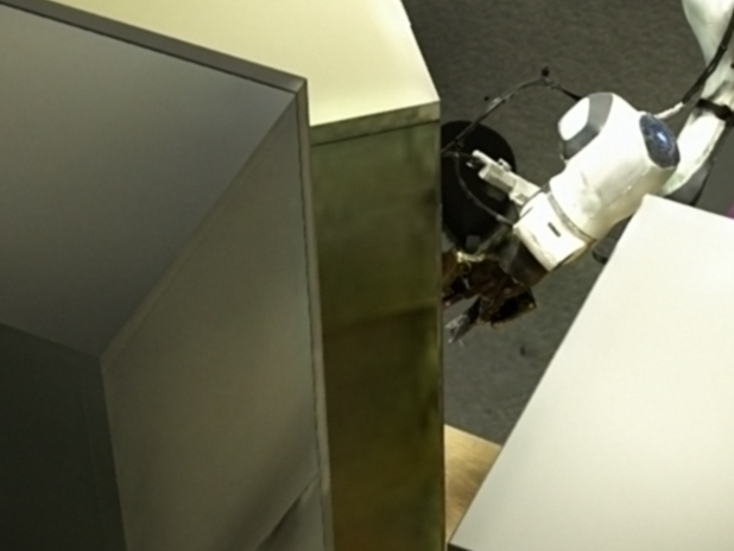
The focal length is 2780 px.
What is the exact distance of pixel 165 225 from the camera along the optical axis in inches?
76.14

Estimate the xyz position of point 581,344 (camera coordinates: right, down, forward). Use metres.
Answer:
(0.198, 0.064, 2.572)

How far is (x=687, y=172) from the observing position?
3.167m

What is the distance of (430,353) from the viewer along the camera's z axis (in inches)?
115.45

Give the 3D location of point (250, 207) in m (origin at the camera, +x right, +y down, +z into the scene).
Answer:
(-0.085, -0.049, 2.010)

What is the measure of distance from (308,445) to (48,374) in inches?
17.19

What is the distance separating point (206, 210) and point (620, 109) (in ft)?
4.103

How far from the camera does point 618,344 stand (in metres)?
2.570

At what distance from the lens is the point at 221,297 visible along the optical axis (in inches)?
79.24

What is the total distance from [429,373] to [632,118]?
375 millimetres

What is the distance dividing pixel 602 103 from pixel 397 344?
41.8 cm

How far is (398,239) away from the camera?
9.178ft

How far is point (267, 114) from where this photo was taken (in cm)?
201.0

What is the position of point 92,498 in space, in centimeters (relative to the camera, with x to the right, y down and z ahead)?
(-19.5, 15.8, 196.9)

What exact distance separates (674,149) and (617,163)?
0.072 m

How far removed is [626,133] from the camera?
3.052 m

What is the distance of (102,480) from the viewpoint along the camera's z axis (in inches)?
76.64
